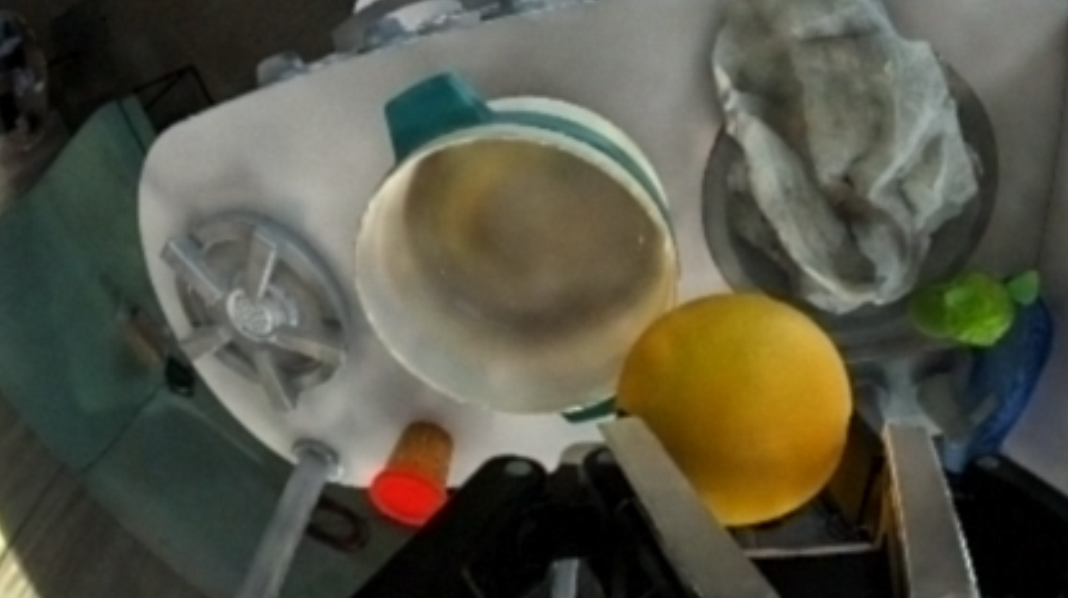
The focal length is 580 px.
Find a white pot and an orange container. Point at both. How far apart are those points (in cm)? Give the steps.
White pot: at (491, 207), depth ≈ 25.1 cm
Orange container: at (432, 444), depth ≈ 35.1 cm
Gap in the image plane ≈ 14.9 cm
Depth gap = 35.1 - 25.1 = 10.0 cm
Straight-line distance = √(gap in the image plane² + depth gap²) = √(14.9² + 10.0²) = 17.9 cm
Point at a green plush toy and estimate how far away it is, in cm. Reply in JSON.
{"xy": [940, 305], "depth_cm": 26.4}
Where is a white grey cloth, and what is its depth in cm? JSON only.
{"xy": [819, 42], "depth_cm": 21.4}
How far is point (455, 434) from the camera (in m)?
0.373
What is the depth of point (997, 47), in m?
0.223
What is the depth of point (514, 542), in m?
0.107
